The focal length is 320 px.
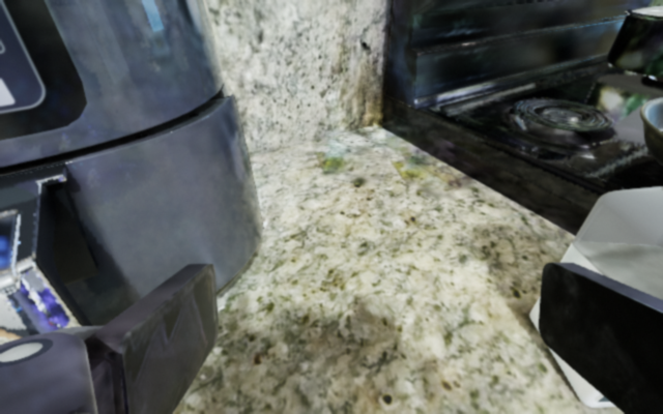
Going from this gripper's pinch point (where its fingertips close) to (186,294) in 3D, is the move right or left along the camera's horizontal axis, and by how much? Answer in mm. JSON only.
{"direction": "left", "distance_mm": 43}

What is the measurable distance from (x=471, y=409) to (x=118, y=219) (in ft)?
0.83

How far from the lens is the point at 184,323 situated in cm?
6.5

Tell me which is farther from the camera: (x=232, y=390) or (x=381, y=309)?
(x=381, y=309)

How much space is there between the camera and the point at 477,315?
10.64 inches

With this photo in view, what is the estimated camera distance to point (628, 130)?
445 millimetres

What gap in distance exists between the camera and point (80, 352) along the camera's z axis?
3.9cm

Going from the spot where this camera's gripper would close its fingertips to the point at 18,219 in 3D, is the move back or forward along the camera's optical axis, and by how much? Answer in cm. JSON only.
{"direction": "forward", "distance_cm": 2.6}

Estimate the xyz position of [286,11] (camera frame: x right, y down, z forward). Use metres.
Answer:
(-0.059, -0.257, 0.415)

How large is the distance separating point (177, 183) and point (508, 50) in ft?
2.01

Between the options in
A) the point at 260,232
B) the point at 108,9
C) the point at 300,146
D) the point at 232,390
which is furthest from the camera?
the point at 300,146

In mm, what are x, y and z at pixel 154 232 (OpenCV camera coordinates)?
(-107, 15, 192)

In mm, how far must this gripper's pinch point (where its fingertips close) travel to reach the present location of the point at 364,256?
232

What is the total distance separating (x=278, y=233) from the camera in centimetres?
35.6

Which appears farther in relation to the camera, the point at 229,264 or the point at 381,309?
the point at 381,309

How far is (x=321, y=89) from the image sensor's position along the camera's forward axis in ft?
1.64

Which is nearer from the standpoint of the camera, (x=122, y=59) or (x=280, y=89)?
(x=122, y=59)

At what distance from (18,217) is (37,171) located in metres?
0.03

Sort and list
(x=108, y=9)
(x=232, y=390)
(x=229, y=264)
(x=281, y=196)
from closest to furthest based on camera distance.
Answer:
(x=108, y=9), (x=232, y=390), (x=229, y=264), (x=281, y=196)

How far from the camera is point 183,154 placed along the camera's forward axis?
187 millimetres

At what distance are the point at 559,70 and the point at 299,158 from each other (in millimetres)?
590

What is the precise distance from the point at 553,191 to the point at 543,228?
0.04 metres

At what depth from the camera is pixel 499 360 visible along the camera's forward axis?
239 millimetres

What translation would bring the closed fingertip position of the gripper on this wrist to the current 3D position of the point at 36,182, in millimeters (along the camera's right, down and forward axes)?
(-142, -34, 42)

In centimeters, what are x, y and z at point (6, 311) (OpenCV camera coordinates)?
(-11.1, 3.6, 10.8)

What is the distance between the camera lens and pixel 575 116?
0.45 m

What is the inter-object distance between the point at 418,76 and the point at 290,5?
0.685 ft
